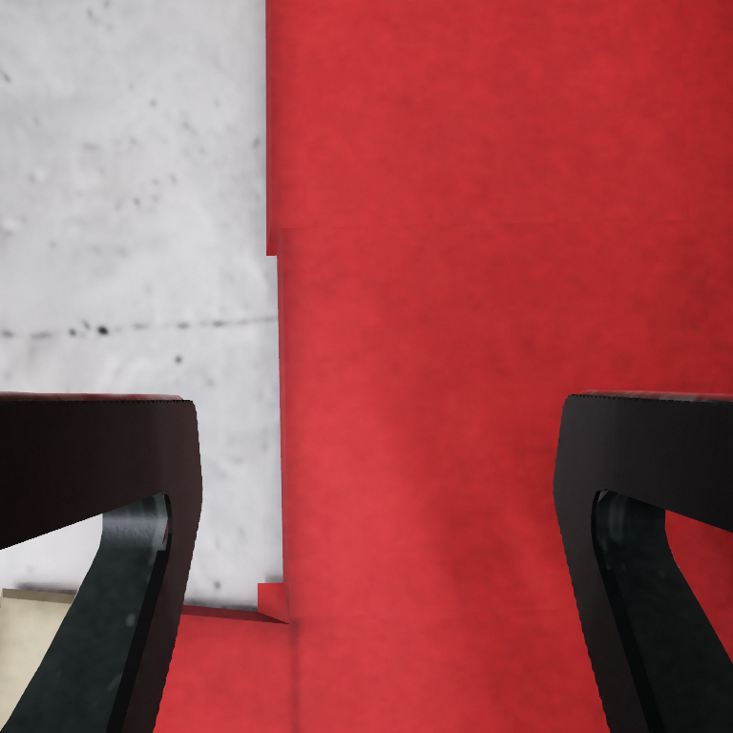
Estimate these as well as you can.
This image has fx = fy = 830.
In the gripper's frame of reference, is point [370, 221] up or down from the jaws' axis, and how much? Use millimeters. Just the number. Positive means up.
+14

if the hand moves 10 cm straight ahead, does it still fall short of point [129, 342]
No

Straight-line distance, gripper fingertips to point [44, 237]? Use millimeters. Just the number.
96

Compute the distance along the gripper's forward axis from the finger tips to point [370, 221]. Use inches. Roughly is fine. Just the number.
3

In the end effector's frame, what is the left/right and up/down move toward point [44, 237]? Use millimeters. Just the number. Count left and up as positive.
[+61, +11]

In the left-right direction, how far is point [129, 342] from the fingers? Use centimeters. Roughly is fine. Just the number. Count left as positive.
+4

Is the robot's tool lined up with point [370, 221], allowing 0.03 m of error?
Yes

